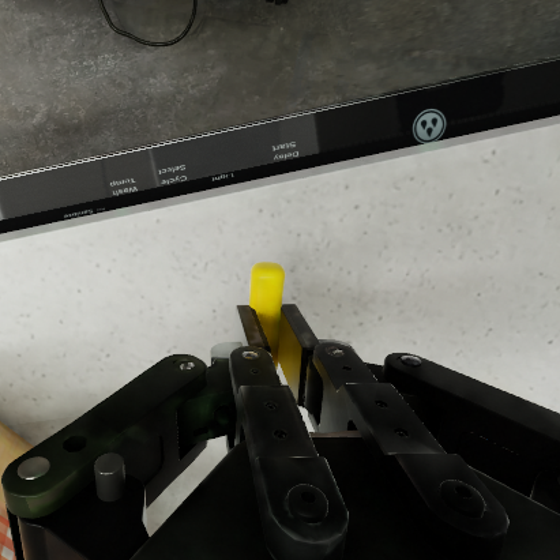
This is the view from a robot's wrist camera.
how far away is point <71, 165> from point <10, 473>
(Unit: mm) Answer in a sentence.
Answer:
The distance from point <10, 473> to point <71, 165> is 211 millimeters.
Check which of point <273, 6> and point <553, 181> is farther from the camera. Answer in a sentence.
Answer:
Of point <273, 6> and point <553, 181>, the one with the larger depth is point <273, 6>.
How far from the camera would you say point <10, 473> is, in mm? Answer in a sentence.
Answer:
Seen from the camera, point <10, 473> lies at a depth of 72 millimeters.
